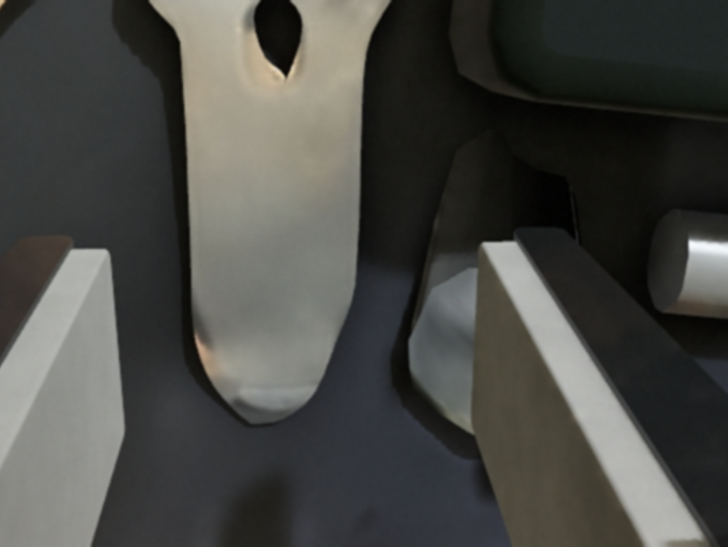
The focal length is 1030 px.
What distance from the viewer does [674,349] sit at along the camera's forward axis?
0.213ft

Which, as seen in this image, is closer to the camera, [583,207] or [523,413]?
[523,413]

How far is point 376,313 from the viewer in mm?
143

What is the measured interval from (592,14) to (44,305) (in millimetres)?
62

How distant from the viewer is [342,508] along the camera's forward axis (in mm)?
149

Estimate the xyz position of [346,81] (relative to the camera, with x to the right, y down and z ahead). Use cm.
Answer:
(-0.2, -2.4, 13.0)

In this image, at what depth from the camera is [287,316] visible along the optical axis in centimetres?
13.8

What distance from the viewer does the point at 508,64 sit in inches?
4.16

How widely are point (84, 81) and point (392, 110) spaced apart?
0.133 ft

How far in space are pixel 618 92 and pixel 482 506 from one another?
0.226 feet

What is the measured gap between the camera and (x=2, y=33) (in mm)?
132

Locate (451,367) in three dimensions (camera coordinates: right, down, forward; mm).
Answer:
(12, 12, 137)

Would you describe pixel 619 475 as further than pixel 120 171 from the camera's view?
No

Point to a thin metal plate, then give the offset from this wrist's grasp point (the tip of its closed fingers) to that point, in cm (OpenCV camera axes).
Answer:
[262,357], offset (-0.8, 0.6, 5.0)

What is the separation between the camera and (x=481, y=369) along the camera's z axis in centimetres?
8.7

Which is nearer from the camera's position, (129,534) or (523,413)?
(523,413)

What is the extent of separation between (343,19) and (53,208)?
46mm

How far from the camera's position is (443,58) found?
0.447 ft
